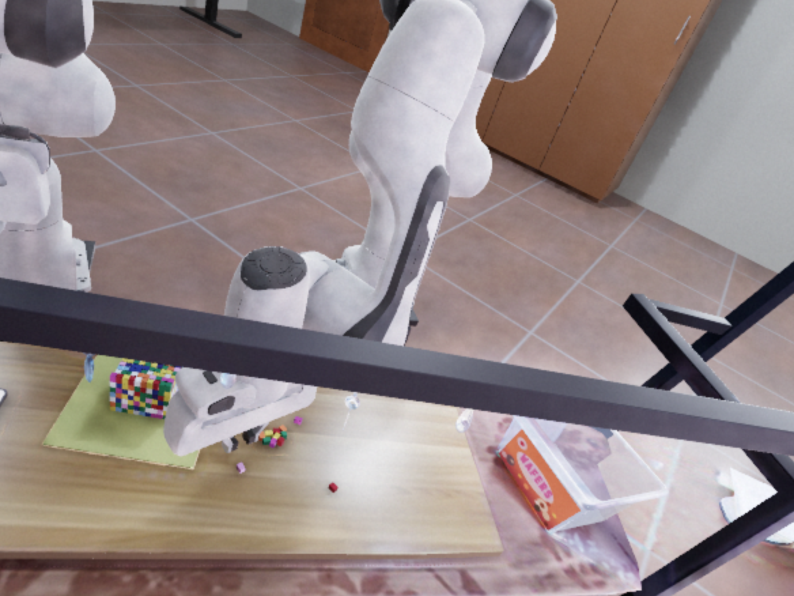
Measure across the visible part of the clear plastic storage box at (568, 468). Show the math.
Actual span ≈ 18.2 cm
Edges: (526, 496), (620, 435)
Apparent span = √((620 - 526)² + (496 - 435)²) = 112 px
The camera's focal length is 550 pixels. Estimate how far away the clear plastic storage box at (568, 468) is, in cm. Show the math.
Distance from the camera = focal length · actual span / apparent span = 550 · 18.2 / 112 = 89.4 cm
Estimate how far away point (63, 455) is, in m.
0.711
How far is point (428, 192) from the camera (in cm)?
59.2
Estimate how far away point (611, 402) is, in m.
0.488
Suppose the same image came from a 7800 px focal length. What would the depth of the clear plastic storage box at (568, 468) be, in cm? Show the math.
Distance from the camera = focal length · actual span / apparent span = 7800 · 18.2 / 112 = 1267.5 cm
